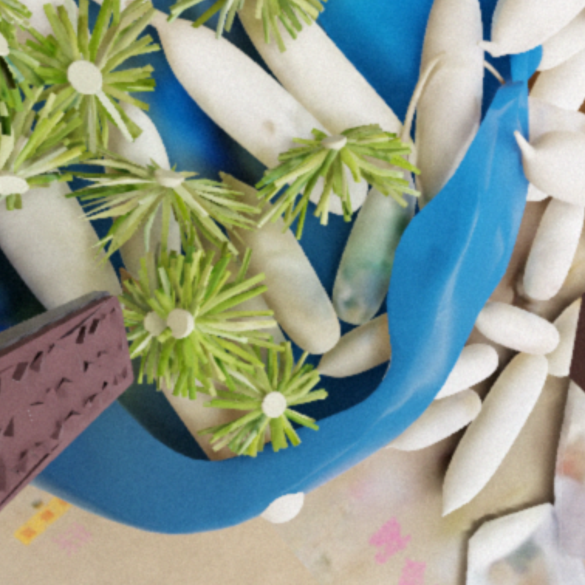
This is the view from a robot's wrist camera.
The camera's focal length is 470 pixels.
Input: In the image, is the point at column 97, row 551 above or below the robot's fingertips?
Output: Below
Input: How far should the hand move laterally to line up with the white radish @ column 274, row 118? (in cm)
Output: Left 7 cm
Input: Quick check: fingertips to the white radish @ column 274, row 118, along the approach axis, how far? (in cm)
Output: About 36 cm
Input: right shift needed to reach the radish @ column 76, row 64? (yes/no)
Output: No
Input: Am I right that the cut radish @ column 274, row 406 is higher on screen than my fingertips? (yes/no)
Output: No
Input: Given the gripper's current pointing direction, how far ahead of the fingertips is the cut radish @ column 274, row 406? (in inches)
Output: About 10 in
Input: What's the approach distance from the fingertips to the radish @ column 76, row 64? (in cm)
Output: About 30 cm
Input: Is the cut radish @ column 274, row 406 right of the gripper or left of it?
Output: Left
